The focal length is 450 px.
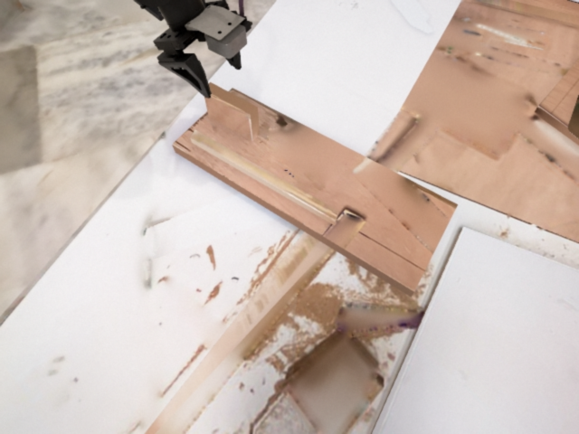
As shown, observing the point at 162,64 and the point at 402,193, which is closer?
the point at 162,64

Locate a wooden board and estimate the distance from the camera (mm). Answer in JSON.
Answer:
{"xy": [394, 221], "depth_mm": 679}

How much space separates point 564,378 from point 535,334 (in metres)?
0.059

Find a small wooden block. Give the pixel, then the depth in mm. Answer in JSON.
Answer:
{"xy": [234, 114], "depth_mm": 730}

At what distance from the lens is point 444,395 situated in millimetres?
560

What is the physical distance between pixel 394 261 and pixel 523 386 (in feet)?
0.721

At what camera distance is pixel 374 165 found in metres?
0.731

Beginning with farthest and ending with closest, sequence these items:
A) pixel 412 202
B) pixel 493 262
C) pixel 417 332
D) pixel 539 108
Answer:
pixel 539 108, pixel 412 202, pixel 493 262, pixel 417 332

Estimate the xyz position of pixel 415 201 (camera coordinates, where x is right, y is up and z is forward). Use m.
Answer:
(0.194, 0.024, 0.695)

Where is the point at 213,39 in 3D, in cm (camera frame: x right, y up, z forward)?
(-9.6, 22.7, 57.7)

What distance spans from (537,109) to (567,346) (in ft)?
1.376

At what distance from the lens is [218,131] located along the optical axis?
777 millimetres

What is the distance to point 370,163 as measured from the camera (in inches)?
28.86

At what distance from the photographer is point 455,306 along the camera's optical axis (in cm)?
61.6

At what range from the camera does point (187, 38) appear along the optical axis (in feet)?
1.969

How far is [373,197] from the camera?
2.299 ft

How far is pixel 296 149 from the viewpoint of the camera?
2.467ft

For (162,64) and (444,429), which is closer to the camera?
(444,429)

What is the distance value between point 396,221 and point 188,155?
35.6 cm
